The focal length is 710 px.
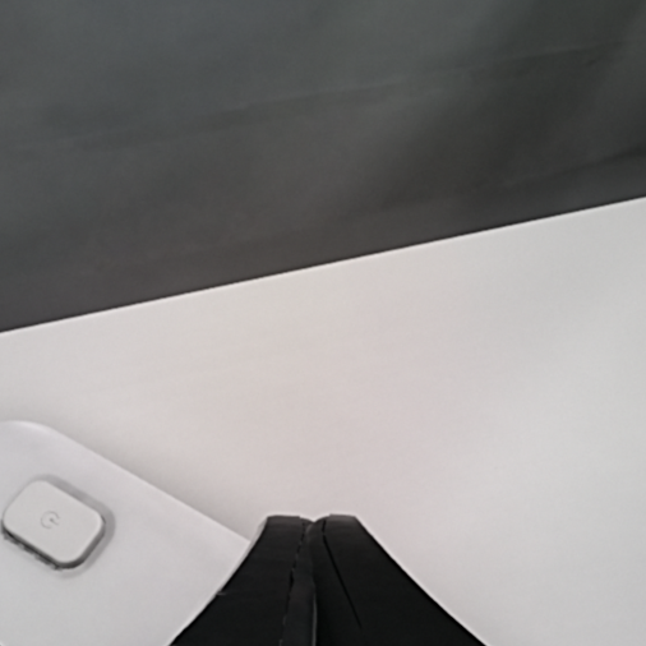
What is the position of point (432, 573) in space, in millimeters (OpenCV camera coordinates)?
(23, 54, 147)

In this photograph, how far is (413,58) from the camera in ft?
2.663

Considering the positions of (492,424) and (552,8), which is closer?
(492,424)

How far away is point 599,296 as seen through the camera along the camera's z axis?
0.195 metres

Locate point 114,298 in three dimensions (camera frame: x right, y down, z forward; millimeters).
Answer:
(-287, -33, 963)

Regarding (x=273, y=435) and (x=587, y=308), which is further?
(x=587, y=308)

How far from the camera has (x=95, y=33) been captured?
689 millimetres

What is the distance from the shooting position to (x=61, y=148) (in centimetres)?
76.8

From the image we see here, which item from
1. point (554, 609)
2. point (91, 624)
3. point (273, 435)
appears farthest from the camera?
point (273, 435)

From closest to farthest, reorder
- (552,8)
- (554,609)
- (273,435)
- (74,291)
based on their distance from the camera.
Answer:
(554,609), (273,435), (552,8), (74,291)

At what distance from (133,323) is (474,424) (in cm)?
9.2

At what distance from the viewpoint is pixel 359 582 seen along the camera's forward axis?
0.056 metres

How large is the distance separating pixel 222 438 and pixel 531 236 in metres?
0.107

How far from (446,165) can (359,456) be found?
83.3 cm

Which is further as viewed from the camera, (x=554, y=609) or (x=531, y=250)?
(x=531, y=250)

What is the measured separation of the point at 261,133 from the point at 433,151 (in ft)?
0.753

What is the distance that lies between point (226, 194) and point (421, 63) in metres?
0.272

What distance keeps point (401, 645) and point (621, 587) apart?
12.1 centimetres

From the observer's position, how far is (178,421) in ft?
0.554

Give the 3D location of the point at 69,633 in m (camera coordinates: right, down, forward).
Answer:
(-0.042, 0.052, 0.112)

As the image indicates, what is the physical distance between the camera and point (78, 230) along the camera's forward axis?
85.7cm

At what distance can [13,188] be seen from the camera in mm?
785

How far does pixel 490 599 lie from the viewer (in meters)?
0.144
